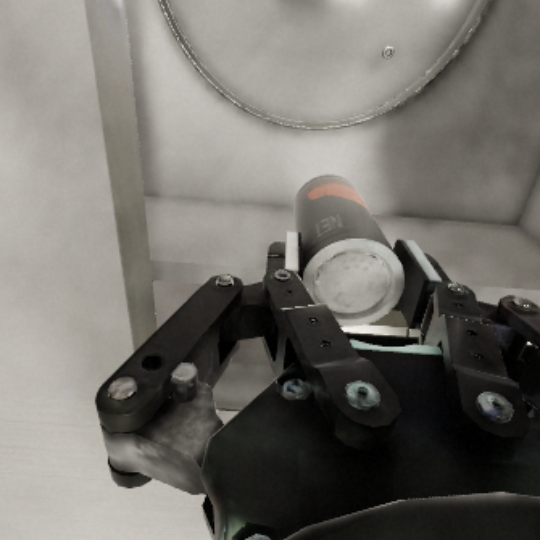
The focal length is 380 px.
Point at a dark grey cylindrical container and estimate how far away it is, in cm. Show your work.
Position in the image: (311, 207)
Edges: (295, 216), (367, 206)
Span in pixels = sqrt((367 - 295)^2 + (216 - 206)^2) = 73 px
Physical span ≈ 3.7 cm
Depth = focal length * physical span / span in pixels = 380 * 3.7 / 73 = 19.3 cm
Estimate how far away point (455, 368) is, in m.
0.08
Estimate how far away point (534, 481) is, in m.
0.07
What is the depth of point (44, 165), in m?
0.15
